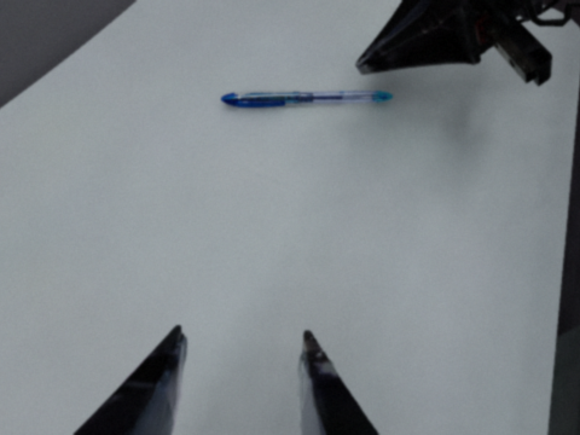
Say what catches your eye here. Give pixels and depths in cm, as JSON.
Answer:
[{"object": "blue pen", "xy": [319, 97], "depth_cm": 33.3}]

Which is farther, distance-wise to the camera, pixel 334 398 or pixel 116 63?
pixel 116 63

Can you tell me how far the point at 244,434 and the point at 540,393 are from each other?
0.171 metres

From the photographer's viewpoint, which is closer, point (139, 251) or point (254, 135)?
point (139, 251)

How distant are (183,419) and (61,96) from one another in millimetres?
276

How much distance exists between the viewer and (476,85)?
14.63 inches

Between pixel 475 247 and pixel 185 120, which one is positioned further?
pixel 185 120

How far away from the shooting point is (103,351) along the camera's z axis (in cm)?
22.2

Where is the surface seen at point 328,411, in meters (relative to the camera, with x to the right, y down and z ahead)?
(0.008, 0.039, 0.078)

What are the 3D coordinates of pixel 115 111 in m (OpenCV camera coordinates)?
(-0.144, -0.087, 0.320)

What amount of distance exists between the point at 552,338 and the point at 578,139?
1.361 metres

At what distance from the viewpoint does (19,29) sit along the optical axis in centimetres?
63.6

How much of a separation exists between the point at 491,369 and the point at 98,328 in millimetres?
233

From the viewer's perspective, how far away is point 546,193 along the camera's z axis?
30.7 centimetres

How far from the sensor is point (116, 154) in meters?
0.297

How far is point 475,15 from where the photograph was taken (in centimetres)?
25.4

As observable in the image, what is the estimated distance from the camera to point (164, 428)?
8.7cm

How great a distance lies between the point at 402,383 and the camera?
0.737 ft
